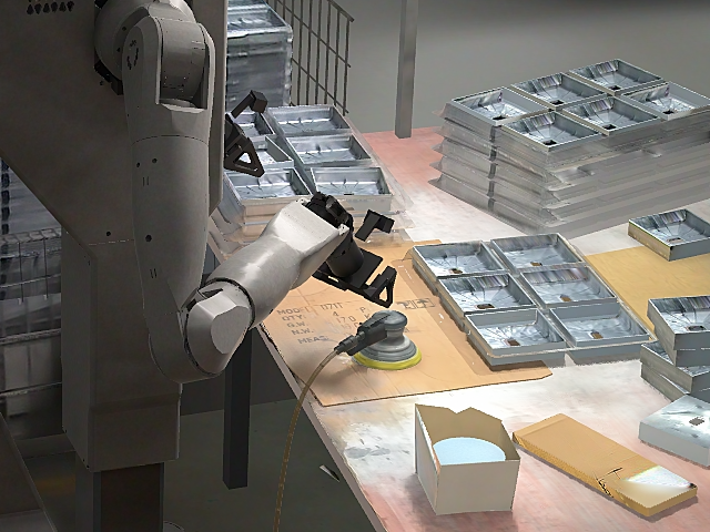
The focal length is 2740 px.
Q1. From the flat brown cardboard box at pixel x=587, y=447, how far is the grey orbital sander at pixel x=369, y=340? Use meters. A rough figure will do.
A1. 0.4 m

Q2. What's the distance to the grey orbital sander at pixel x=369, y=340 from the camera position? Use meters. A rough figure will do.
A2. 4.5 m

Q3. Hey, which is nearer the camera, the point at x=80, y=18 or the point at x=266, y=152?
A3. The point at x=80, y=18

Q4. Say whether the point at x=249, y=133 sits closer to the lens than the point at x=87, y=241 does. (yes/no)
A4. No

Q5. Give the depth of the flat brown cardboard box at pixel x=587, y=447 relative to the camera. Use meters. A rough figure will do.
A5. 4.3 m

Q6. Camera-to-point at x=343, y=146 range? Use meters. A rough figure will do.
A6. 5.2 m

Q7. What's the camera's distance to the point at x=588, y=453? Use meters. A rough figure will do.
A7. 4.2 m

